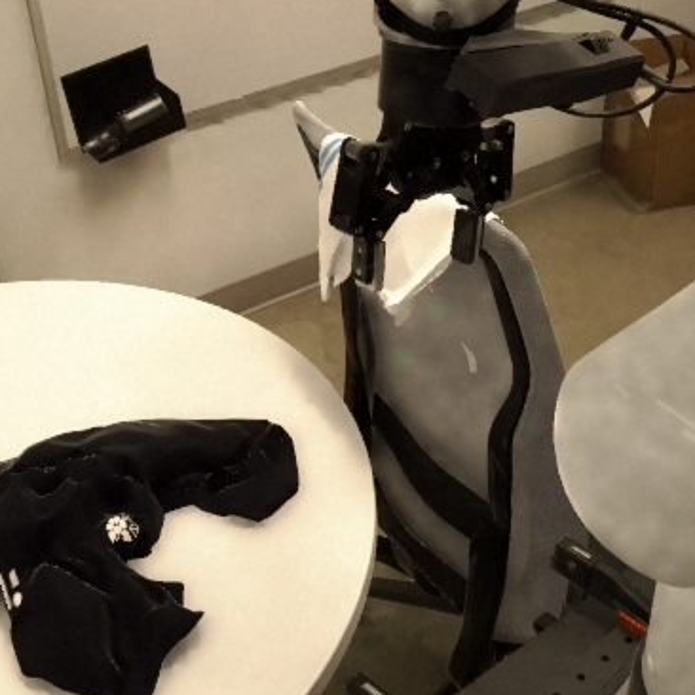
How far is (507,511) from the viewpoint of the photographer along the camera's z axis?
1.238 m

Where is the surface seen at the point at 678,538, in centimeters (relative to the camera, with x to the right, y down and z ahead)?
(11.5, 6.6, 39.0)

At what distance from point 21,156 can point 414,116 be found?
1665mm

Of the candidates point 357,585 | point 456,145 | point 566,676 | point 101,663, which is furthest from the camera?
point 357,585

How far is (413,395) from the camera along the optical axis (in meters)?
1.404

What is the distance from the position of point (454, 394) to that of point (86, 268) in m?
1.307

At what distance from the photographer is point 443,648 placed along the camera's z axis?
1.846m

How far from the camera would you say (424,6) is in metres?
0.638

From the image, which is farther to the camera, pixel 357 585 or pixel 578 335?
pixel 578 335

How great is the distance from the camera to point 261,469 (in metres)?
1.116

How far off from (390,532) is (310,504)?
0.383 meters

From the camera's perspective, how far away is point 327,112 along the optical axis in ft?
8.410

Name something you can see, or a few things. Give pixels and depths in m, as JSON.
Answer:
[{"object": "black shirt", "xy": [71, 521], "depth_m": 1.003}]

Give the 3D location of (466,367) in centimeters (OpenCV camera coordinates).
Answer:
(13.3, 2.2, 124.0)

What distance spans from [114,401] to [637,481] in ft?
3.067

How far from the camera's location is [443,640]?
1.859 m

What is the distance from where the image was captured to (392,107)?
2.236 ft

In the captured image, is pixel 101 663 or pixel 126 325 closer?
pixel 101 663
